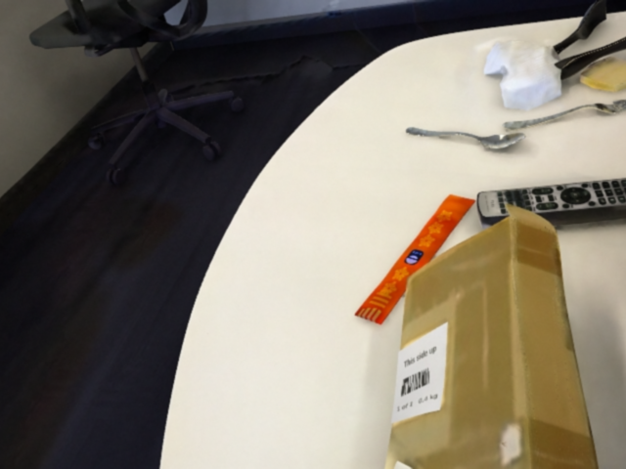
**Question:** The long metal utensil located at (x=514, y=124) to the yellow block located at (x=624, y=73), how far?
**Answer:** Approximately 17.9 cm.

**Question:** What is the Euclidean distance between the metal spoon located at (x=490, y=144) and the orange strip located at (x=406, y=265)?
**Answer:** Approximately 24.9 cm.

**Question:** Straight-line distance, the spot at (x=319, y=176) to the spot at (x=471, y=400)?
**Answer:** Approximately 48.1 cm.

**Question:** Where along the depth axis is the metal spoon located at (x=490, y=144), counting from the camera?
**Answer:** Approximately 82.8 cm.

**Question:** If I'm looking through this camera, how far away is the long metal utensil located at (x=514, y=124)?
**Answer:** Approximately 85.3 cm.

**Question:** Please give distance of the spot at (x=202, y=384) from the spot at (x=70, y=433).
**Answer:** Approximately 114.1 cm.

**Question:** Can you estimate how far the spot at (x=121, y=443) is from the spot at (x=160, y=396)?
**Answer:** Approximately 14.6 cm.

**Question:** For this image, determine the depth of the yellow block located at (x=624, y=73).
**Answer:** Approximately 88.3 cm.

